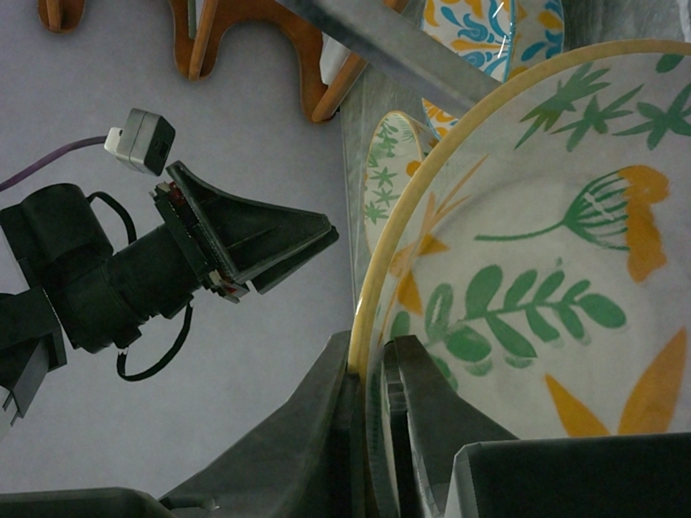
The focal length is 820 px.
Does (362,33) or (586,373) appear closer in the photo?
(586,373)

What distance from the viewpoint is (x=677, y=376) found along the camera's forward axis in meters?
0.19

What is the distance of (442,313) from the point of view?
0.571 feet

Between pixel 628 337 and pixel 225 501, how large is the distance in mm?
140

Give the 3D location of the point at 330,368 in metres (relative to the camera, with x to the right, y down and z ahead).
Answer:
(-0.002, 0.016, 0.121)

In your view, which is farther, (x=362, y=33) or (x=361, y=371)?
(x=362, y=33)

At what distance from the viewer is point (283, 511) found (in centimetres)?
6.9

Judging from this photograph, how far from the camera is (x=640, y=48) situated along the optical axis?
5.55 inches

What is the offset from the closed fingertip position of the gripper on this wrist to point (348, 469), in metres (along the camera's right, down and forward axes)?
(-0.004, 0.015, -0.041)

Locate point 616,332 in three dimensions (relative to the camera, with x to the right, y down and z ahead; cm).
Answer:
(6.3, 1.7, 19.0)

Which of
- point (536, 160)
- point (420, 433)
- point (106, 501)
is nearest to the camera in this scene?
point (106, 501)

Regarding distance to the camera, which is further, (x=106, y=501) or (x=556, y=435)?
(x=556, y=435)

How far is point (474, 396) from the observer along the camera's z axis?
17.8cm

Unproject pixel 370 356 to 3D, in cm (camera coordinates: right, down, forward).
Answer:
(0.4, 1.5, 12.6)

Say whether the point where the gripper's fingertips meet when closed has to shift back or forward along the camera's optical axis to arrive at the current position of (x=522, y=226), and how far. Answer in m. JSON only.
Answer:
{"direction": "forward", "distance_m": 0.037}

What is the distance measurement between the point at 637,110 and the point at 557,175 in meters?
0.03

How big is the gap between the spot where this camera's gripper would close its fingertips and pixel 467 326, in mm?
41

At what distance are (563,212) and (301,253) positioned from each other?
461 millimetres

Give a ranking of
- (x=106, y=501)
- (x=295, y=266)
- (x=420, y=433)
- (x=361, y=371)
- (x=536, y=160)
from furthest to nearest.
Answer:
(x=295, y=266)
(x=536, y=160)
(x=361, y=371)
(x=420, y=433)
(x=106, y=501)

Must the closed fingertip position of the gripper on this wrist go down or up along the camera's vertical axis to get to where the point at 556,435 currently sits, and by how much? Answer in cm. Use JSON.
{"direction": "down", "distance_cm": 2.8}

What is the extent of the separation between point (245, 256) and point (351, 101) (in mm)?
299

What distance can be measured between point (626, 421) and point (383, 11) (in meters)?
0.12

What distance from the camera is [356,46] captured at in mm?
224

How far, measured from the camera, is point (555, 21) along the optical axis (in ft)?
1.40

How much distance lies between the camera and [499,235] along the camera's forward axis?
0.583 ft

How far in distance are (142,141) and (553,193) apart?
479mm

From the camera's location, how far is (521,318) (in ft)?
0.60
